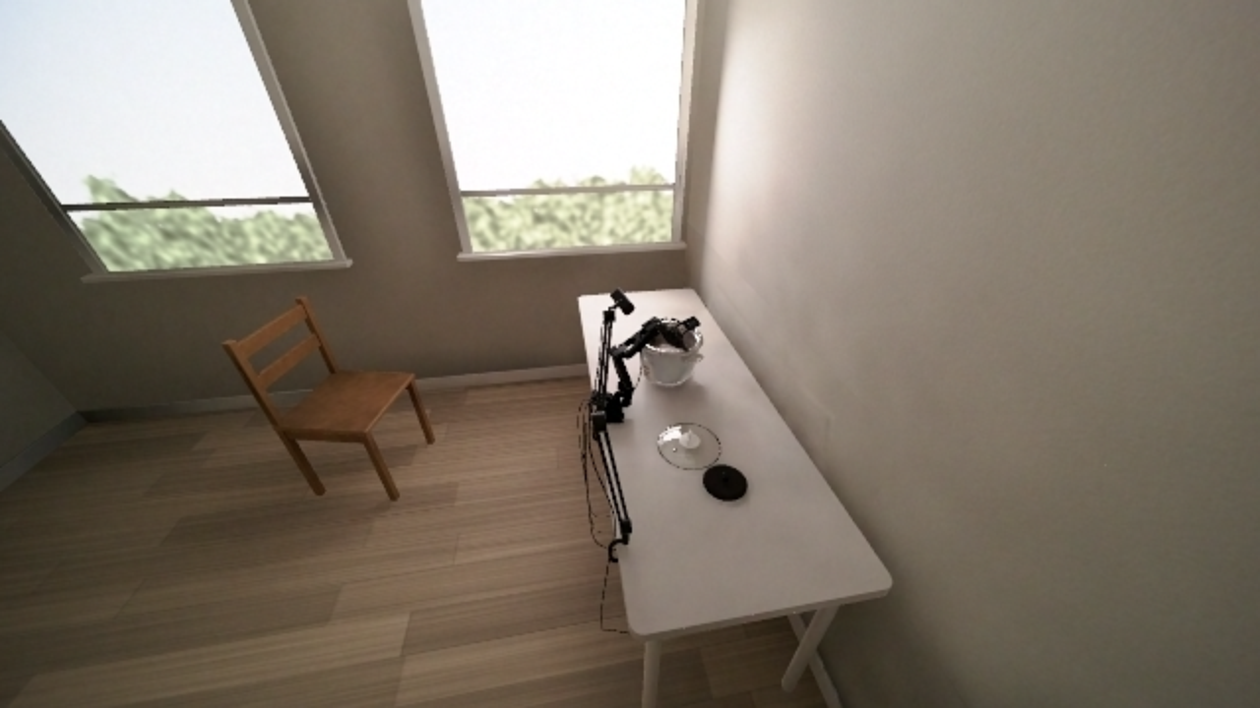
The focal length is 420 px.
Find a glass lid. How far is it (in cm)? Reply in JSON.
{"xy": [701, 445], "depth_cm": 128.9}
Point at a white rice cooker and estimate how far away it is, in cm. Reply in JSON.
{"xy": [660, 374], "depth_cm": 148.3}
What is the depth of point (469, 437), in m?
2.36
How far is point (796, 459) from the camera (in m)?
1.27
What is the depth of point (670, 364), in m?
1.45
